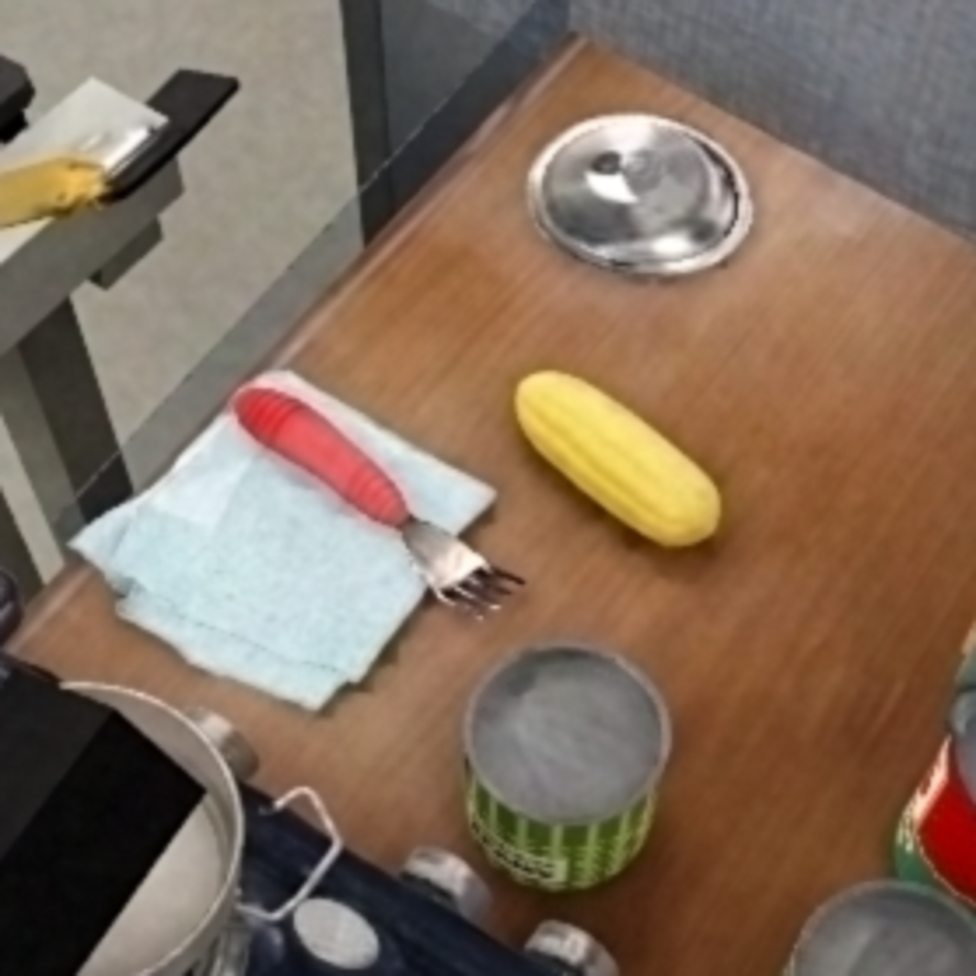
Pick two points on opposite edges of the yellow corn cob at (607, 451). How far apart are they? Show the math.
True size ≈ 9.2 cm
Edges: (521, 382), (711, 534)
Apparent size = √((711 − 521)² + (534 − 382)²) = 243 px
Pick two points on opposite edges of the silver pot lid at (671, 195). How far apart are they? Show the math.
True size ≈ 9.4 cm
Edges: (528, 195), (751, 195)
Apparent size = 751 − 528 = 223 px
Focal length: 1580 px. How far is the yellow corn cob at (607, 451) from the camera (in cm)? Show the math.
Depth = focal length × true size / apparent size = 1580 × 9.2 / 243 = 59.8 cm
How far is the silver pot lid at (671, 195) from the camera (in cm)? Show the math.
Depth = focal length × true size / apparent size = 1580 × 9.4 / 223 = 66.6 cm
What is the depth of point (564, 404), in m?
0.575
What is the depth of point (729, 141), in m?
0.688
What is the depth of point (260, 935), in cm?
45.4
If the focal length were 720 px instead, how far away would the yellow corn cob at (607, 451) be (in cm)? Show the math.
Depth = focal length × true size / apparent size = 720 × 9.2 / 243 = 27.3 cm
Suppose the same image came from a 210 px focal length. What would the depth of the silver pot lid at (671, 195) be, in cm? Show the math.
Depth = focal length × true size / apparent size = 210 × 9.4 / 223 = 8.9 cm
